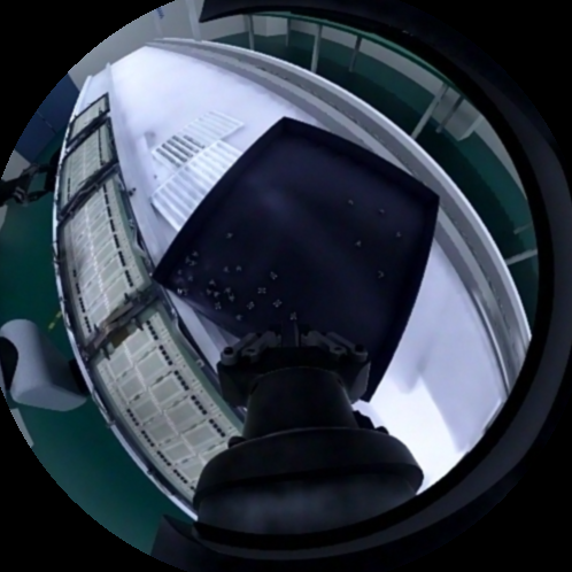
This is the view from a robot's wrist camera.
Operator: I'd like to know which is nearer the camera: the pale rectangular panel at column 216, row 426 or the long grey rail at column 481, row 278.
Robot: the pale rectangular panel
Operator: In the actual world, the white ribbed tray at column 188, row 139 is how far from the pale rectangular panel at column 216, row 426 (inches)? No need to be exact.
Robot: Close to 24 in.
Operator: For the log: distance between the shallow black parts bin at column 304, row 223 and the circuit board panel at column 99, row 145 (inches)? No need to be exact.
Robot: Around 27 in.
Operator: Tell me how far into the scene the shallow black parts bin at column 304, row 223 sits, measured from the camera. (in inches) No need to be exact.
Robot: 12 in, roughly.
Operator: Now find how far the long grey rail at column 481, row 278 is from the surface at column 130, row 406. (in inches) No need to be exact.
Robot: Looks like 29 in.
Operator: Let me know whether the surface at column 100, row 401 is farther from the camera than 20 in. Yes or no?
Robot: no
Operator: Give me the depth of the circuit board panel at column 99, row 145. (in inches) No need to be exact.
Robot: 14 in from the camera.
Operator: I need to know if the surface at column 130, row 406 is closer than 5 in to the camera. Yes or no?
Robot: no
